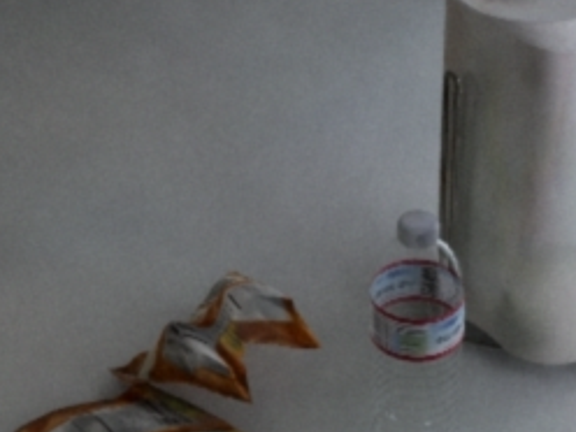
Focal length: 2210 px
> How far is the white paper towel roll at (542, 138) located from the point at (228, 29)? Measure in cm. Number only.
57
> What's the z-distance of the white paper towel roll at (542, 138) from the camera? Measure in cm. Number only.
151
> From this vantage point, how far off is the point at (159, 419)? Measure in cm. Number only.
157
> What is the depth value of the point at (298, 344)? Measure in cm. Number only.
160
> Camera distance of the point at (293, 414)? Measure in cm. Number only.
162
> the point at (228, 29) or the point at (31, 310) nearer to camera
point at (31, 310)
